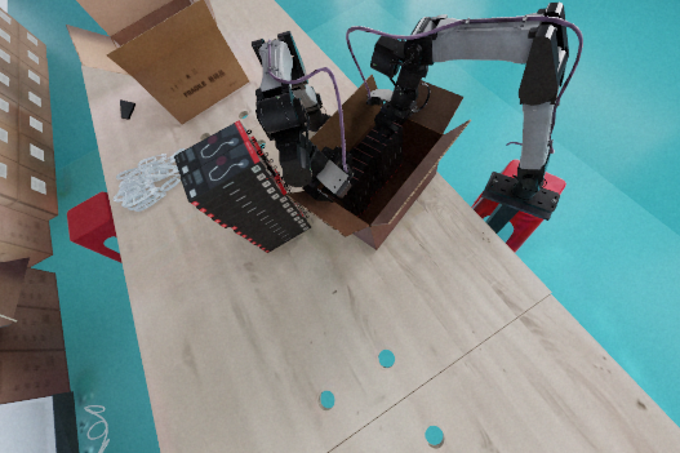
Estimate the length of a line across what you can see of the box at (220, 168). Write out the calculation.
Real span ≈ 8.1 cm
Opposite edges: (215, 158), (231, 188)
Span in the image = √((231 - 215)² + (188 - 158)²) = 34 px
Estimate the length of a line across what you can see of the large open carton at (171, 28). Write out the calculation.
Real span ≈ 47.1 cm
Opposite edges: (99, 69), (211, 7)
Span in the image = √((211 - 99)² + (69 - 7)²) = 128 px
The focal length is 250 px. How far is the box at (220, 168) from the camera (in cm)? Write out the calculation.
Distance = focal length · real span / span in the image = 250 · 8.1 / 34 = 59.6 cm
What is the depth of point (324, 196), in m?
0.62
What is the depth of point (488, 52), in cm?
46.8
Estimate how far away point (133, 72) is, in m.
0.94
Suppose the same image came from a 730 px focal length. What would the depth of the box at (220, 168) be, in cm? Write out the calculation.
Distance = focal length · real span / span in the image = 730 · 8.1 / 34 = 173.9 cm
